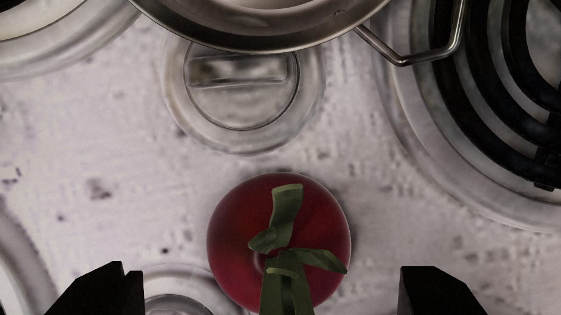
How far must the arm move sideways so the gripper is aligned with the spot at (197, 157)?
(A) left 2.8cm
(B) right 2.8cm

(A) left 2.8cm

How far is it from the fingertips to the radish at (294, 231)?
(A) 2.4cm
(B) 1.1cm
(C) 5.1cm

(C) 5.1cm

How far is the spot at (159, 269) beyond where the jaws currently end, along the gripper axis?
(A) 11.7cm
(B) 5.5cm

(B) 5.5cm

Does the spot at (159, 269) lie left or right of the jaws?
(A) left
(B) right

(A) left

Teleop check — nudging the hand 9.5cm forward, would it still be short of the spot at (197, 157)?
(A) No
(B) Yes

(A) No

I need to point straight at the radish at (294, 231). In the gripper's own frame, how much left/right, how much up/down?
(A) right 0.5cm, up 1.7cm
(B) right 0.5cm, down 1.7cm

(B) right 0.5cm, down 1.7cm

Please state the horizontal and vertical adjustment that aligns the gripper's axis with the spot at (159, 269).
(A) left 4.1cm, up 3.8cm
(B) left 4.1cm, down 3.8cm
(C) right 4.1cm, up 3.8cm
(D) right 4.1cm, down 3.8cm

(B) left 4.1cm, down 3.8cm

